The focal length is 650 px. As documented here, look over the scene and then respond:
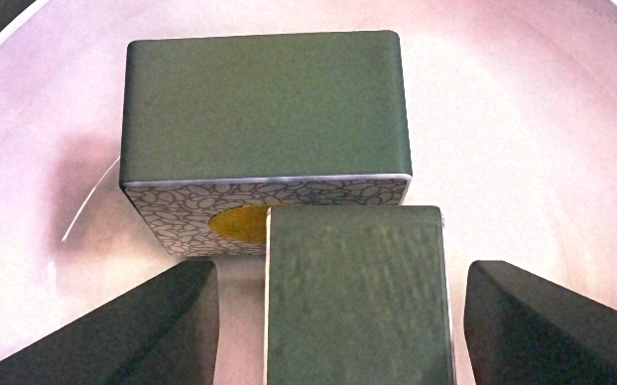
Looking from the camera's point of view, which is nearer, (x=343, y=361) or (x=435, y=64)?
(x=343, y=361)

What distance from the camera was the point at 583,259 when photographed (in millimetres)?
109

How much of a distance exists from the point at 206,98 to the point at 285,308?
29mm

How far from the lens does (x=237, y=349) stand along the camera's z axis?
0.348 feet

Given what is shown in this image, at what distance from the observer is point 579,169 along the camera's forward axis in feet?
0.37

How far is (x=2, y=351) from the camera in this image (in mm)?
99

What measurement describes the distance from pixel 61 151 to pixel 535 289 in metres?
0.08

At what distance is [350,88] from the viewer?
0.08m

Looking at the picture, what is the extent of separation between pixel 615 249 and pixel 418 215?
5.1cm

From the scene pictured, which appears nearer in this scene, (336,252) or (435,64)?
(336,252)

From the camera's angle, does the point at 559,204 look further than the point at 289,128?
Yes

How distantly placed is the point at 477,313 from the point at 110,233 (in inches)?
2.56

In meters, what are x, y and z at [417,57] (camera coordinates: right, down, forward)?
(0.020, -0.025, 0.121)

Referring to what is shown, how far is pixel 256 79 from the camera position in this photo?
3.23 inches

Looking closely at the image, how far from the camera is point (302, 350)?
2.70 inches

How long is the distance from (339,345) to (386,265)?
0.40 inches

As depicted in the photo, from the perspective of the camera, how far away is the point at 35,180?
0.11 metres

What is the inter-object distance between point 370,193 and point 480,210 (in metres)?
0.04

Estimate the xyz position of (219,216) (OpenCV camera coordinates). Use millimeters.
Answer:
(-12, 3, 89)

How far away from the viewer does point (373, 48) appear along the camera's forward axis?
0.274 ft

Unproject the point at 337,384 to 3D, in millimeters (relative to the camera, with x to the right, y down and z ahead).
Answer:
(3, 20, 67)
